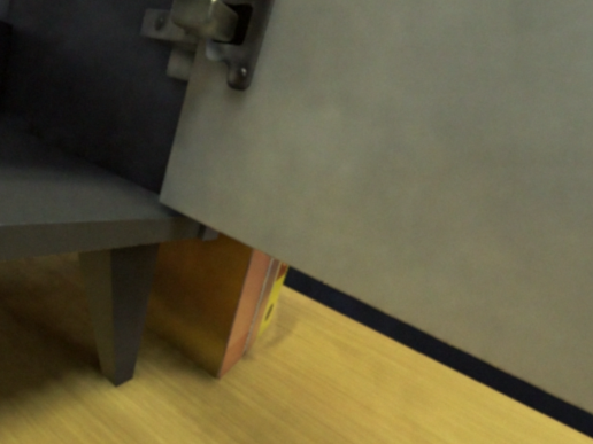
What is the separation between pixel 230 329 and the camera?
0.904ft

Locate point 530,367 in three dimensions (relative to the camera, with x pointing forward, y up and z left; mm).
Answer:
(139, -49, -77)

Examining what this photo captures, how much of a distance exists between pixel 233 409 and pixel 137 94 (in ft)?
0.796

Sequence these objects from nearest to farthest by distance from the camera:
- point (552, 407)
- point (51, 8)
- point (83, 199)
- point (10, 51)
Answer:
1. point (83, 199)
2. point (51, 8)
3. point (10, 51)
4. point (552, 407)

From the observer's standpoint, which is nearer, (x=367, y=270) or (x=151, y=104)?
(x=367, y=270)

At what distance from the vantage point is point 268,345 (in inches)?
14.46

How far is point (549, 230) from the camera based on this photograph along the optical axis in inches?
5.32

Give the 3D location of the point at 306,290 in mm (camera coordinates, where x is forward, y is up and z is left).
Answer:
(1031, -189, -15)

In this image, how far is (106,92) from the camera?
26.5 cm

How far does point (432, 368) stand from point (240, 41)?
418mm

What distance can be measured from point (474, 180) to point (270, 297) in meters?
0.249

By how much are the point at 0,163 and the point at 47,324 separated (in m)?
0.146

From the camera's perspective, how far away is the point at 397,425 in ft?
1.067

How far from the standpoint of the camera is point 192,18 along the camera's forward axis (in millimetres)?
167

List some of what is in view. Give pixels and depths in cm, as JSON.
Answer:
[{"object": "book", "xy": [267, 285], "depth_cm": 31.4}]

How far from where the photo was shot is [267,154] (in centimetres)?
17.6

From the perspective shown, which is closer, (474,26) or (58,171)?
(474,26)

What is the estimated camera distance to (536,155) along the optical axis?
0.136 metres
